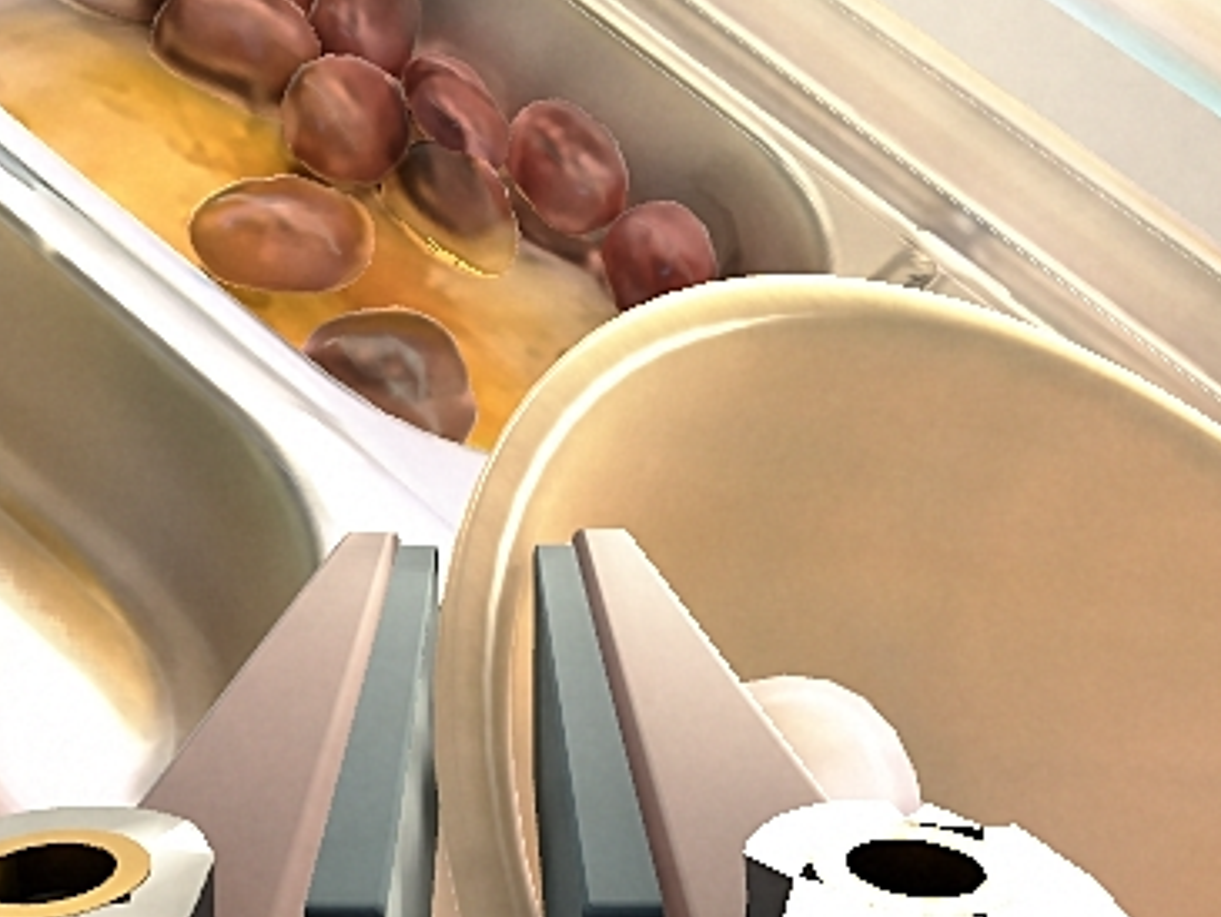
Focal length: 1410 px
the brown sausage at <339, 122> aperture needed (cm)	4.5
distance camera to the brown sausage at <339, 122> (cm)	47.4
